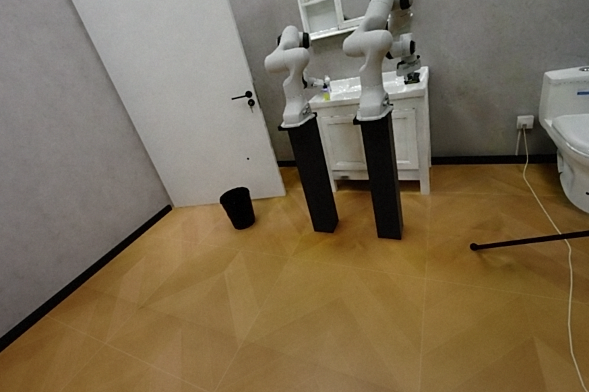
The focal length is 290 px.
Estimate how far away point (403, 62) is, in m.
1.907
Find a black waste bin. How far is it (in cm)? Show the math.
Position in the image: (234, 209)
Opposite edges: (230, 189), (249, 226)
Size in the image = √((249 − 230)² + (226 − 189)²) = 42 px
True size ≈ 33.9 cm
Depth = focal length × true size / size in the image = 290 × 33.9 / 42 = 234.1 cm
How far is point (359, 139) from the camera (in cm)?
212.8
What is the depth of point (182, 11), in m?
2.026
